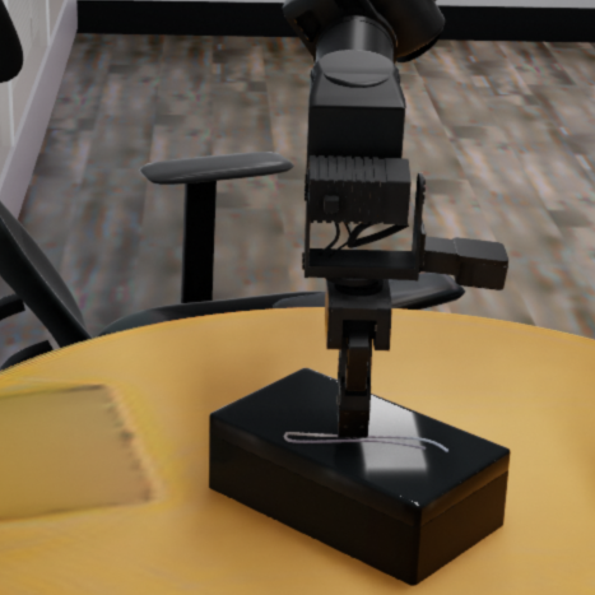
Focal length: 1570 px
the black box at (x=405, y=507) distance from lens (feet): 4.3
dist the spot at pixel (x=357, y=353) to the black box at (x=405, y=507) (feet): 0.4
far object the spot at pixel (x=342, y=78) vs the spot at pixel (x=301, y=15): spot at pixel (x=301, y=15)
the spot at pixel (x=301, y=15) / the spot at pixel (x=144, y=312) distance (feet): 3.2
